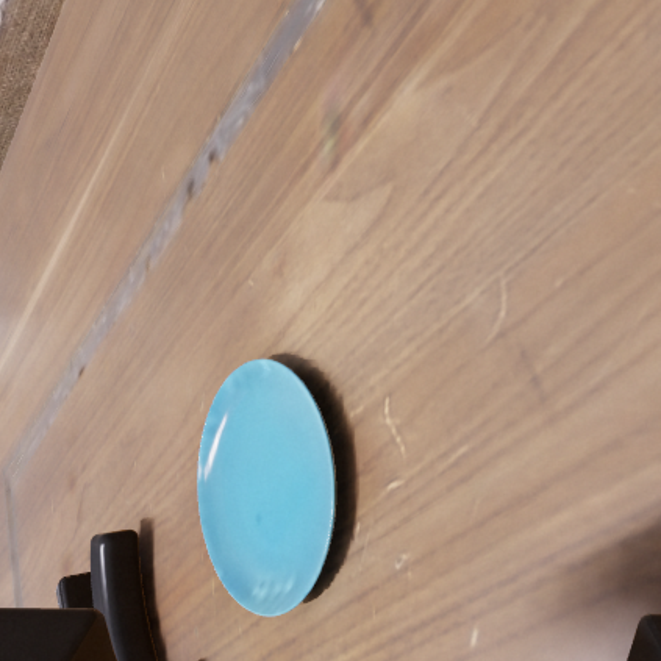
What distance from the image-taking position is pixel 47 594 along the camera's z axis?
502 mm

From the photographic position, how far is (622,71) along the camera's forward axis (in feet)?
0.585

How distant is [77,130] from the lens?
20.39 inches

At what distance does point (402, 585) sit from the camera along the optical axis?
22.7 centimetres

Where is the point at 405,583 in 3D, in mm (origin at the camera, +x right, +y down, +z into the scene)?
(25, 82, 226)

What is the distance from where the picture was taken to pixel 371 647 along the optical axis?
0.236 meters

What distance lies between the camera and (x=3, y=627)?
49 millimetres

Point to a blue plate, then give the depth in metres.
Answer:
[250,475], 0.300 metres

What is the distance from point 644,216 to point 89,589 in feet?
1.194

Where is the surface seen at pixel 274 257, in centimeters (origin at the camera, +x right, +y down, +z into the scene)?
(-2.2, -3.0, 30.3)

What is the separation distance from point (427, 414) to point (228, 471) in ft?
0.399

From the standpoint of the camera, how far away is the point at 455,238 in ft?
0.723

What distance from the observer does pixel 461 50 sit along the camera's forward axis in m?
0.225
